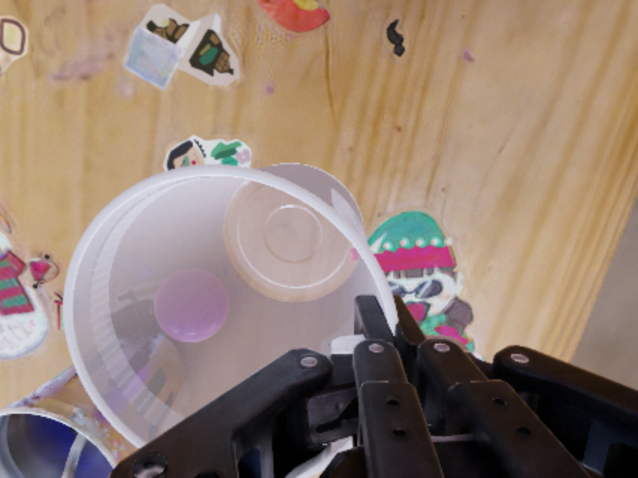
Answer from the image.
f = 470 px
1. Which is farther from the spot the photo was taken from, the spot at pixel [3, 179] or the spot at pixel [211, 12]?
the spot at pixel [3, 179]
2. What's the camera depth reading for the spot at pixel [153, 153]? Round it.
32 centimeters
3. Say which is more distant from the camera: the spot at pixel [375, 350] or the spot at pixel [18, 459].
the spot at pixel [18, 459]
